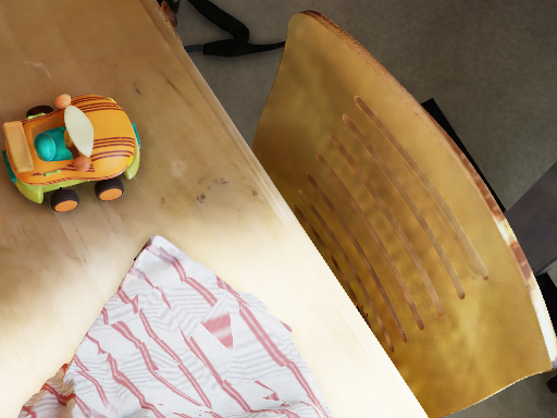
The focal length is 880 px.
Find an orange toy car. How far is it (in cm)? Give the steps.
Position in the image: (97, 145)
Edge pixels: (6, 167), (138, 134)
Span in the image = √((138 − 6)² + (167 − 134)²) = 136 px
Physical span ≈ 12.3 cm
Distance = focal length × physical span ÷ span in the image = 880 × 12.3 ÷ 136 = 79.6 cm
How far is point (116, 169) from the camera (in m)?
0.780
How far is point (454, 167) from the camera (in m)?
0.778
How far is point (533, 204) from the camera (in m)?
1.274
